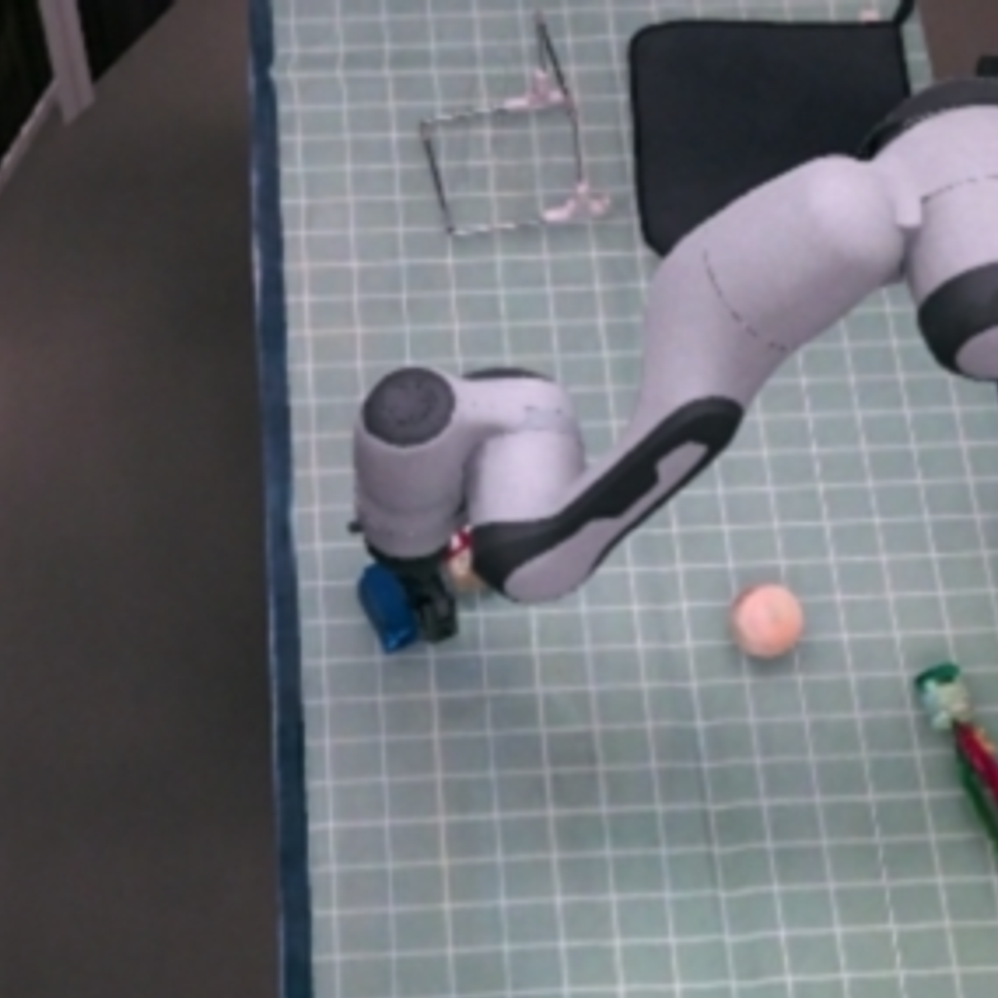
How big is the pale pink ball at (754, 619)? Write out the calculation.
Real size ≈ 6.2 cm
Edge pixels: (729, 619), (801, 619)
Size in the image = 801 - 729 = 72 px
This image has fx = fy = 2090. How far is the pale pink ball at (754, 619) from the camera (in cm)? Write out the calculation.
Depth = focal length · real size / size in the image = 2090 · 6.2 / 72 = 180.0 cm
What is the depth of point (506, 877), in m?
1.80
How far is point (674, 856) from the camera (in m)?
1.81
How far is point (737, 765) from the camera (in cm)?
184.2
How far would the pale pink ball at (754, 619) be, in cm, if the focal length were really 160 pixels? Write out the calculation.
Depth = focal length · real size / size in the image = 160 · 6.2 / 72 = 13.8 cm
